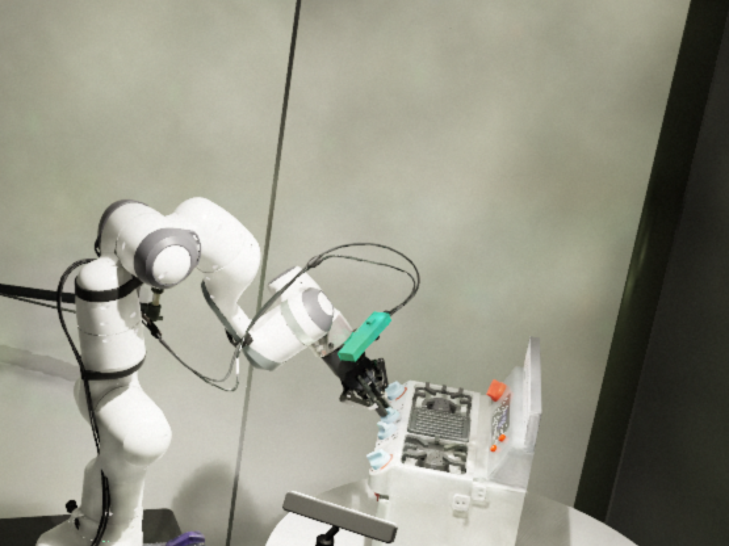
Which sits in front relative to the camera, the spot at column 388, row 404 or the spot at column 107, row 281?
The spot at column 107, row 281
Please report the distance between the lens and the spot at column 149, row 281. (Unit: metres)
2.13 m
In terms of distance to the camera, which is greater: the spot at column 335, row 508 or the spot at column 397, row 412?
The spot at column 397, row 412
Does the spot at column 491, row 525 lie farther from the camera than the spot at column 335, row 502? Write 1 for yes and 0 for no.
0
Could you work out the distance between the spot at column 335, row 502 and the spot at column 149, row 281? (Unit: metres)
1.02 m
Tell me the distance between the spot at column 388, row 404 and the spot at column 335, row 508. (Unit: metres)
0.66 m
